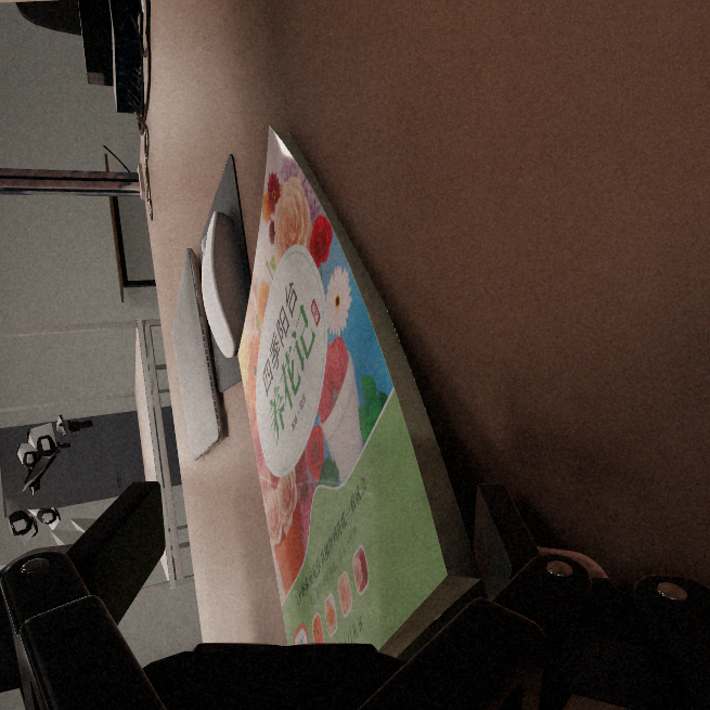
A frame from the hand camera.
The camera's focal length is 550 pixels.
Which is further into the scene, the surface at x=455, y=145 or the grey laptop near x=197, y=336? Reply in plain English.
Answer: The grey laptop near x=197, y=336 is more distant.
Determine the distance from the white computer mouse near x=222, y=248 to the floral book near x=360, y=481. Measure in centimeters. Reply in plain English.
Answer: Somewhere around 26.3 centimetres.
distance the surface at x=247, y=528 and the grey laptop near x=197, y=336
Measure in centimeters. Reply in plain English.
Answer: Around 21.1 centimetres.
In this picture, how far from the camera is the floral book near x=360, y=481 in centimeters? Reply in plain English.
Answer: Roughly 19.5 centimetres.
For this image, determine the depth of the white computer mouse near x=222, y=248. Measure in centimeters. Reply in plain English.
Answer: Roughly 40.5 centimetres from the viewpoint.
